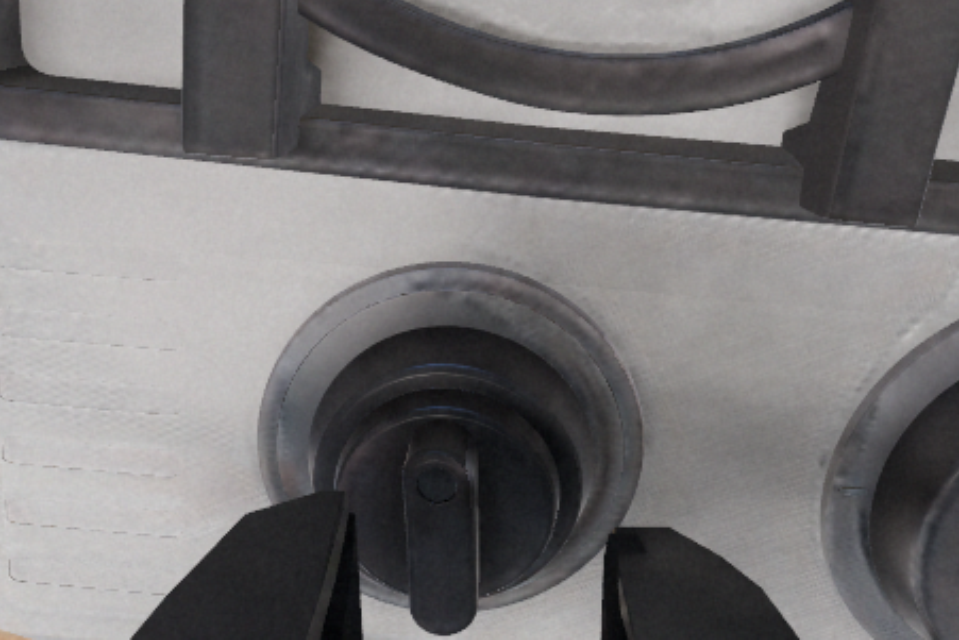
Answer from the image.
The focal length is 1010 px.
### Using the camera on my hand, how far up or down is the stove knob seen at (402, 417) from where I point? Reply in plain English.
In the tool frame, the up-or-down offset from the tool line to the stove knob seen at (402, 417) is 0.010 m up.

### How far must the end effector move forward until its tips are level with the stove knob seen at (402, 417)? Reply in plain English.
In the pointing direction, the distance still to close between the jaws and the stove knob seen at (402, 417) is 0.018 m.

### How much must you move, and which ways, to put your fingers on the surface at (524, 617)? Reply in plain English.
Seen from the gripper's frame, the fingertips reach the surface at (524, 617) by moving 0.004 m to the right, 0.028 m down and 0.032 m forward.

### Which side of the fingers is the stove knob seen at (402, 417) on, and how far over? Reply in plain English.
Centering the tool tip on the stove knob seen at (402, 417) calls for a sideways translation of 0.010 m to the left.

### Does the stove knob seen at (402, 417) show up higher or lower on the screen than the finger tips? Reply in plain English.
In the camera image, the stove knob seen at (402, 417) appears higher than the finger tips.

